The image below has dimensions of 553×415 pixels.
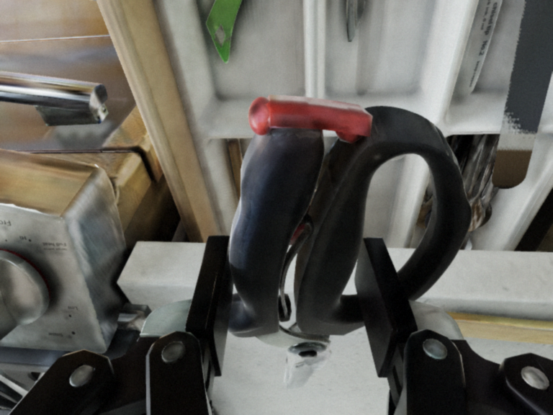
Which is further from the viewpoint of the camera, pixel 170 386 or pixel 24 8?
pixel 24 8

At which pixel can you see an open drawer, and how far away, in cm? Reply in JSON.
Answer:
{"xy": [167, 120], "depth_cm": 24.3}

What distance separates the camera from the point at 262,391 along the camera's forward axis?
37.5 centimetres

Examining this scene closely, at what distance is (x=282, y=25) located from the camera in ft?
0.87

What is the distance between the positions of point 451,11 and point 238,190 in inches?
9.44

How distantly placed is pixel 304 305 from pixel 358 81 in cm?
22.1

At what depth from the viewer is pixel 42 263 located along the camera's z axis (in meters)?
0.22

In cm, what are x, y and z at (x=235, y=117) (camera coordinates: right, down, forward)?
(-3.4, -7.5, 29.4)

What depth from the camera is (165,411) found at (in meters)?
0.07

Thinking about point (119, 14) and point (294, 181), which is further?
point (119, 14)

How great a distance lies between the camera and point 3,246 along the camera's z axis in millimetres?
217

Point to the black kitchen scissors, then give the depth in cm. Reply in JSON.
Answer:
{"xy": [269, 161], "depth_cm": 7.4}

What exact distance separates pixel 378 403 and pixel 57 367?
1.199 feet

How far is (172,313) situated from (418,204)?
0.894ft

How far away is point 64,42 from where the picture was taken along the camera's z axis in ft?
1.66

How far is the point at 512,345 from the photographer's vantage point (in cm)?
25.2

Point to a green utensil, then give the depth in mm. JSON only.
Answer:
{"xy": [217, 20], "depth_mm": 260}

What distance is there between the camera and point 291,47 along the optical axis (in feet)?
0.90

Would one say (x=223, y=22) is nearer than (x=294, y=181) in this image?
No

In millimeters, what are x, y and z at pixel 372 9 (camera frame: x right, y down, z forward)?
(68, -141, 252)
